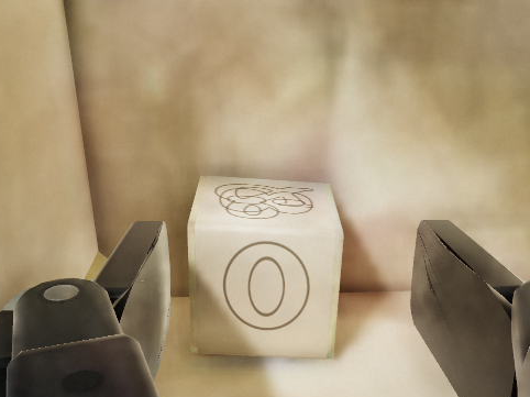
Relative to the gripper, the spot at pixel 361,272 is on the right.
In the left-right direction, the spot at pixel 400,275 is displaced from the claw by 0.030 m to the right.
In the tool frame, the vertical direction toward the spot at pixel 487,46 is up.
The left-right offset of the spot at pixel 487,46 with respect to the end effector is 0.043 m to the right.
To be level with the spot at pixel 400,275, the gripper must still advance 0.022 m.
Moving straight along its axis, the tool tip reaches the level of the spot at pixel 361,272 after 0.022 m.
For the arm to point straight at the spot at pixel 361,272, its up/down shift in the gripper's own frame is 0.010 m down.
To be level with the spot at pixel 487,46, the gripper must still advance 0.014 m.
